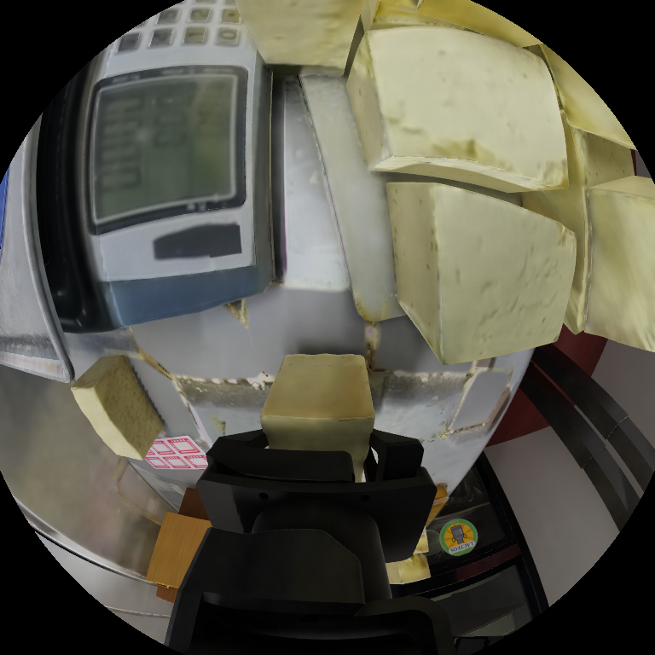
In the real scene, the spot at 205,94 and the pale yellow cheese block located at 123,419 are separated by 30.0 cm, point to point.
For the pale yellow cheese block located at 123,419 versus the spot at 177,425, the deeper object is the spot at 177,425.
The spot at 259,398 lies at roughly 24.0 cm from the camera.
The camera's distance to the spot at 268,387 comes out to 23.3 cm.
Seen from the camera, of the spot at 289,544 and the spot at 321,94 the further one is the spot at 321,94.
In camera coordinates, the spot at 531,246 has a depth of 9.8 cm.
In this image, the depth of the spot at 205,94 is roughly 8.1 cm.
